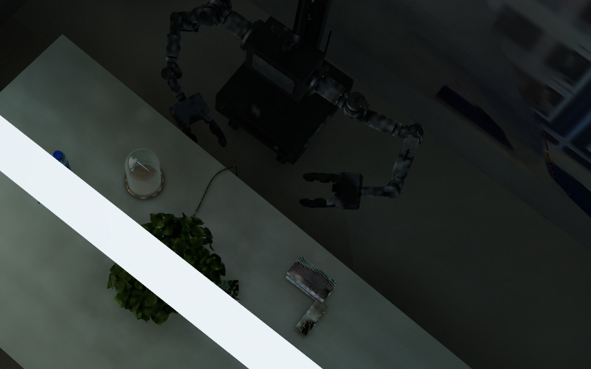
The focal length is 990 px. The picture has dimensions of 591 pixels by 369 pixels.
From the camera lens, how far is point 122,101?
15.149 ft

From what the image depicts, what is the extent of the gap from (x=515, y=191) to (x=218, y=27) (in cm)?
191.0

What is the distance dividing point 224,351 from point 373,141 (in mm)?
1712

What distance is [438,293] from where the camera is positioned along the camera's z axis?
522.7 centimetres

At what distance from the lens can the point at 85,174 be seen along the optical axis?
4483 millimetres

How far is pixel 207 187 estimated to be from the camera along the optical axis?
14.825 feet

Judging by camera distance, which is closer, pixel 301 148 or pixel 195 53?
pixel 301 148

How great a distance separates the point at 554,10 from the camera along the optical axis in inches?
157.49

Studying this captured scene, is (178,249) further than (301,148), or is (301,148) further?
(301,148)

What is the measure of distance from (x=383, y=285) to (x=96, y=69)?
1.86 metres

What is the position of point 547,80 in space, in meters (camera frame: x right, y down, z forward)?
(1.128, -0.466, 4.409)

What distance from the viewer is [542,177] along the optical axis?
201.02 inches

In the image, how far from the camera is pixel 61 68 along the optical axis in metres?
4.64

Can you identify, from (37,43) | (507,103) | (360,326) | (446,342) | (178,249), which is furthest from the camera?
(37,43)

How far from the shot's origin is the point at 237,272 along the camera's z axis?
14.435 ft

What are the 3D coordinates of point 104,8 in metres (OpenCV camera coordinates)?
(-1.086, -1.002, 5.593)

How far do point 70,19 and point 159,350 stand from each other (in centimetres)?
220.4

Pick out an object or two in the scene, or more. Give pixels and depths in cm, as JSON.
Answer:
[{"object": "rectangular container", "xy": [315, 283], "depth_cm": 426.9}, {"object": "clear dome cover", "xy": [142, 175], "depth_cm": 424.0}, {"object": "small rectangular block", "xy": [312, 318], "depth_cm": 430.7}]
